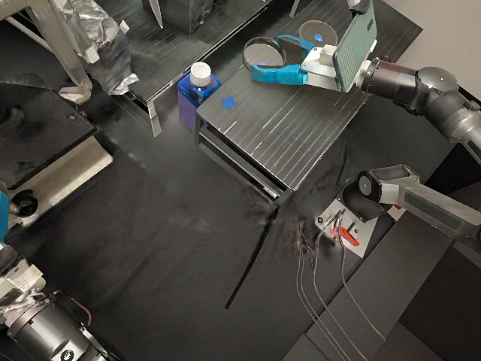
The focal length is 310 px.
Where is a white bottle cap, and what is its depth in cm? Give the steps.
Position in the image: (203, 78)
Endpoints: (200, 61), (200, 86)
Apparent size = 86 - 61 = 25 px
Actual size ~ 4.7 cm
Distance from the camera = focal length * actual size / apparent size = 310 * 4.7 / 25 = 58.3 cm
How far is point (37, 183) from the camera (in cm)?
59.0
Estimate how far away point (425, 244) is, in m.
0.770
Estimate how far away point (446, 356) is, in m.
1.340
